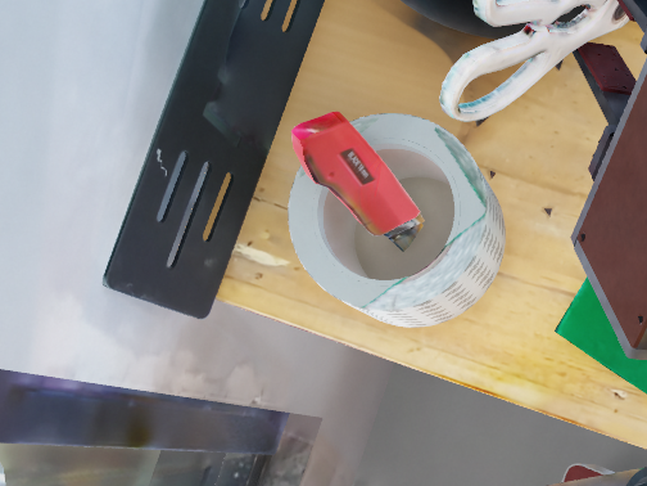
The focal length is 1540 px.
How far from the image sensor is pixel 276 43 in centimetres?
94.8

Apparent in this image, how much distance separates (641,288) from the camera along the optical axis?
0.643 metres

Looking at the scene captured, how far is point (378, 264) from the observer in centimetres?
94.0

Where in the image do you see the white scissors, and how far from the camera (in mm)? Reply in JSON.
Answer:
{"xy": [557, 37], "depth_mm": 719}

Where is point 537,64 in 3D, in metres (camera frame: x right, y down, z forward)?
(0.101, -0.084, 0.727)

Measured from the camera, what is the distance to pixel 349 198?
848mm

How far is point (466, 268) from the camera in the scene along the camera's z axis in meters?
0.830

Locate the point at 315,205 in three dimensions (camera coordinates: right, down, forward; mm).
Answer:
(-5, -21, 853)

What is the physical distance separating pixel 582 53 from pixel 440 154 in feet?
0.409

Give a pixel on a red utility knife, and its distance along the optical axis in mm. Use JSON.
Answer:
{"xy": [319, 144], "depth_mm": 796}

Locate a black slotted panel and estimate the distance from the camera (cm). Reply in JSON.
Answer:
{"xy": [220, 58], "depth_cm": 91.3}

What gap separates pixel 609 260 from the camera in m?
0.672

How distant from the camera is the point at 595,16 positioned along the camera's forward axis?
0.736 metres

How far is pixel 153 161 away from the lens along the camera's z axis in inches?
35.05

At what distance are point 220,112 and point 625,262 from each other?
33.9cm
